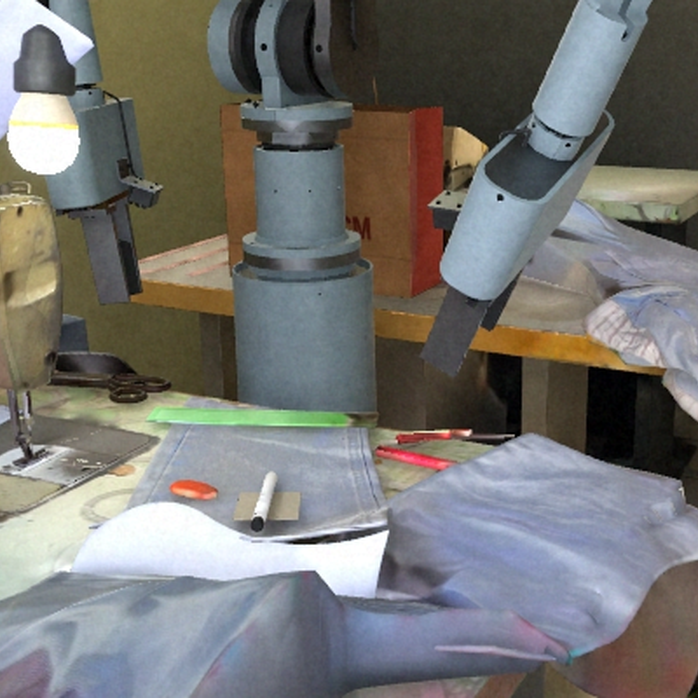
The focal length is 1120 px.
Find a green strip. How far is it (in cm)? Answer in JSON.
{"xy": [360, 421], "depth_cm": 102.7}
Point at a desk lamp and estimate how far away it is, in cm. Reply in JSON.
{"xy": [16, 61], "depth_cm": 78.1}
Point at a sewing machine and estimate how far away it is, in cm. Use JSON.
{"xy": [0, 313], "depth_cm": 87.7}
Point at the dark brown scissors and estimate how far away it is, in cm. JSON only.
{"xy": [103, 379], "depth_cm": 113.4}
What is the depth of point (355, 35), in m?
1.182
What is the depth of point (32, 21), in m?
0.785
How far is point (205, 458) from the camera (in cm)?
96.1
